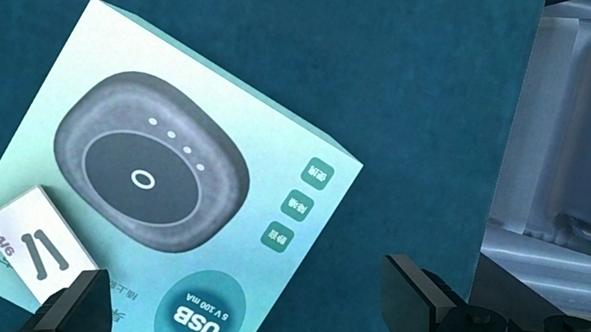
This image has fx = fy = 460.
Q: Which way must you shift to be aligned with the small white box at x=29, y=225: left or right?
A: left
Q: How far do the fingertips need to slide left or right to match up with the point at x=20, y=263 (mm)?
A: left 109 millimeters
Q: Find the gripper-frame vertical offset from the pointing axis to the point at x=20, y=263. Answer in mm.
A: down 22 millimeters
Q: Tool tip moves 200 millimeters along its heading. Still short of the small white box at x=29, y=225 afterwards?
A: no
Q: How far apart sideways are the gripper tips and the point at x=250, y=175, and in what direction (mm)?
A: right 4 millimeters
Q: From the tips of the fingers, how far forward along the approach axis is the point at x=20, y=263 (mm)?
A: 77 millimeters
